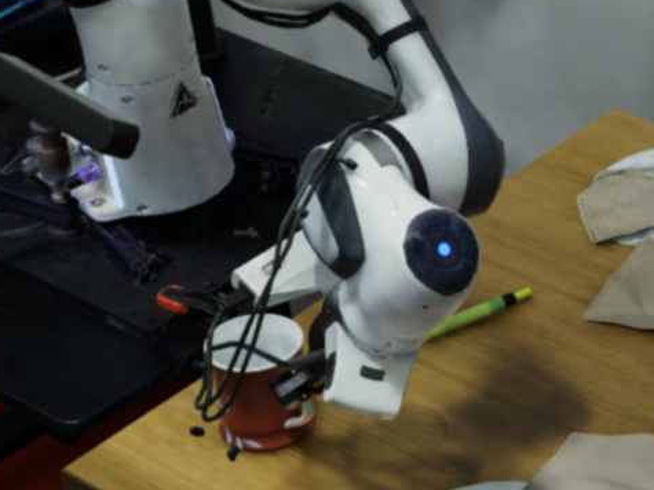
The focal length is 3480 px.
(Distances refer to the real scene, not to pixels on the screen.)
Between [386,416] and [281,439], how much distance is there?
0.264 m

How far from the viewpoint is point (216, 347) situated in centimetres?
293.2

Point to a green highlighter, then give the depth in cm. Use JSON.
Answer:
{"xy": [481, 309], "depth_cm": 329.8}

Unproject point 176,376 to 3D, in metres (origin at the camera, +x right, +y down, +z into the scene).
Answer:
(-0.202, 0.177, 4.689)

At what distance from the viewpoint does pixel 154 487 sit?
3.155m

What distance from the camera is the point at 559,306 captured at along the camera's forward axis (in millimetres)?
3304

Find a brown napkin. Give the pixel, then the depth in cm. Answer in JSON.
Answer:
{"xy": [600, 205], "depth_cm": 342.1}

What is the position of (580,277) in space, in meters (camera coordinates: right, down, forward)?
(0.243, 0.031, 3.340)

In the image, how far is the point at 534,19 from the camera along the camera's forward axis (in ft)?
12.338

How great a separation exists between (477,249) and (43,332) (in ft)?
2.252

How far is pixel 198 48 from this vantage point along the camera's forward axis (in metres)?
3.782

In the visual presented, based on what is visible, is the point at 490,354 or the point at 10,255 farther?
the point at 10,255

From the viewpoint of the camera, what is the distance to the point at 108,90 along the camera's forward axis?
11.150 ft

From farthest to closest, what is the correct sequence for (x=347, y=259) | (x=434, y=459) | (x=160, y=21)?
(x=160, y=21)
(x=434, y=459)
(x=347, y=259)

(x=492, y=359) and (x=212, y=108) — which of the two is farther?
(x=212, y=108)

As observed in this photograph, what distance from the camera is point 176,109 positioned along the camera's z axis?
11.183 feet

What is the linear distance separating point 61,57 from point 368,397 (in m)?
1.048

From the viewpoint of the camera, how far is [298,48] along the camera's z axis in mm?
4121

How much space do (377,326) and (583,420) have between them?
33.8cm
